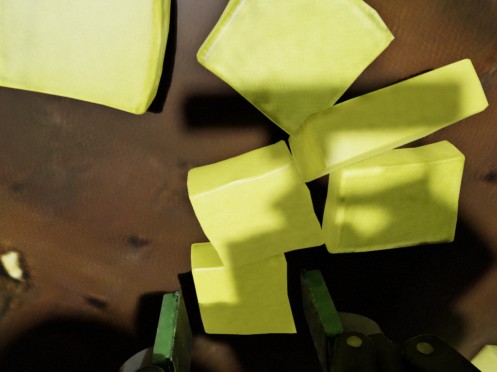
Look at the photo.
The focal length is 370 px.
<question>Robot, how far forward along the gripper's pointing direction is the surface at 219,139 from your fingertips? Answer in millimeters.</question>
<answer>6 millimeters.</answer>
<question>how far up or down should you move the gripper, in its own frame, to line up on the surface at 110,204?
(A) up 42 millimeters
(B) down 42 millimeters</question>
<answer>A</answer>
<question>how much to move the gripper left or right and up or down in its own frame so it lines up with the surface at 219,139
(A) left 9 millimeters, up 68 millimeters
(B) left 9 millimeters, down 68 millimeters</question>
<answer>A</answer>
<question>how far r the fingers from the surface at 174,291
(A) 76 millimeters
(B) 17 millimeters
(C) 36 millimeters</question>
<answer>C</answer>
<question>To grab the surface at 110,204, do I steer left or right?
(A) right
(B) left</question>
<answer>B</answer>
